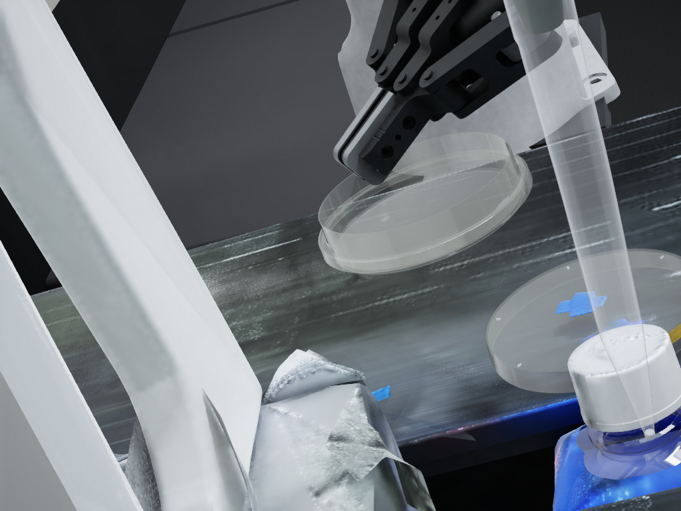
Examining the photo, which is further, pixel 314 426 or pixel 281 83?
pixel 281 83

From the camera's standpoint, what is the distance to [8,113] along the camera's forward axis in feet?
1.327

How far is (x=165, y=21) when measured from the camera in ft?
6.645

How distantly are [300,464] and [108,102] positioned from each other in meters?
1.304

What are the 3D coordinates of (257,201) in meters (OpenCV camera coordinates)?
(-0.072, -0.047, 1.480)

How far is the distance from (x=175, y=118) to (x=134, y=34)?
201 mm

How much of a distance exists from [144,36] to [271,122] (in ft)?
1.174

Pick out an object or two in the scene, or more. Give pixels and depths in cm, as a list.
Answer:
- petri dish [410, 233]: 68.9 cm

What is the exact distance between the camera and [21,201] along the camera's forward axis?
420 mm

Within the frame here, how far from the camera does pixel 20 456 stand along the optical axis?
0.524 ft

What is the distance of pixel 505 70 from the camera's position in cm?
72.0

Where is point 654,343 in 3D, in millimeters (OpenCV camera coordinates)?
(114, 32, 624)

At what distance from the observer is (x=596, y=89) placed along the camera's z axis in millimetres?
1114

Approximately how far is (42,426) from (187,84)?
66.30 inches

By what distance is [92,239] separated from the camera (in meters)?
0.428

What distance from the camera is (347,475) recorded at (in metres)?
0.485

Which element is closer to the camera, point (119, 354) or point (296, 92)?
point (119, 354)

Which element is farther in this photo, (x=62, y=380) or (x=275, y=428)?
(x=275, y=428)
